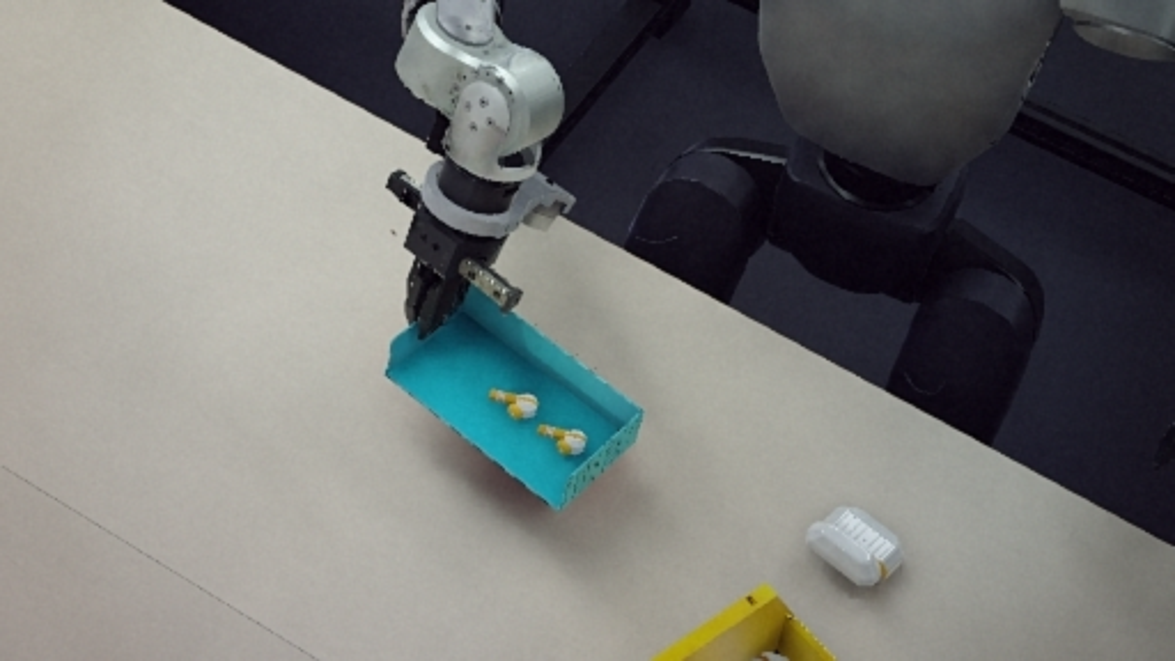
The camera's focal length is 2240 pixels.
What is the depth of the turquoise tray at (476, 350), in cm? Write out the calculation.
Physical span ~ 8.1 cm
Opposite edges: (472, 442), (551, 342)
Span in the image = sqrt((551 - 472)**2 + (442 - 342)**2) = 127 px
Depth = focal length * physical span / span in the image = 2240 * 8.1 / 127 = 142.9 cm
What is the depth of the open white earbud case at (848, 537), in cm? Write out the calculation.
Physical span ~ 5.5 cm
Opposite edges: (824, 518), (892, 573)
Span in the image = sqrt((892 - 824)**2 + (573 - 518)**2) = 87 px
Depth = focal length * physical span / span in the image = 2240 * 5.5 / 87 = 141.6 cm
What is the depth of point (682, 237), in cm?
176.5
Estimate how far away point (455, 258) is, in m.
1.341
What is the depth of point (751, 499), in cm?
147.0
